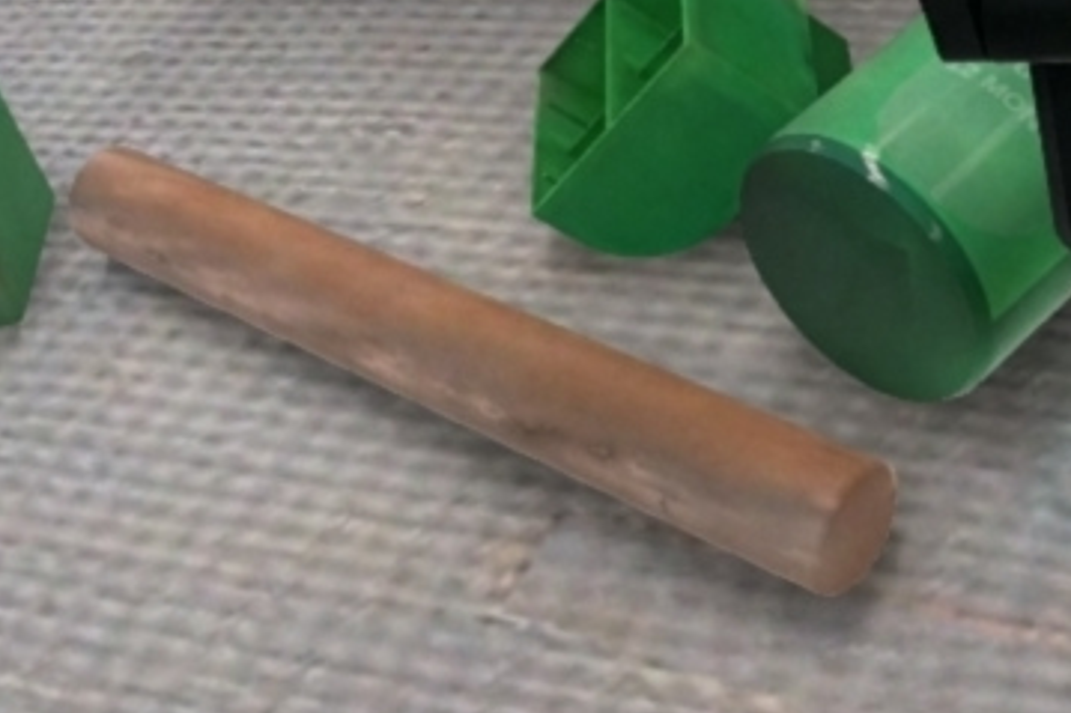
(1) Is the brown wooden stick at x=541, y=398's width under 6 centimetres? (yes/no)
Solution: yes
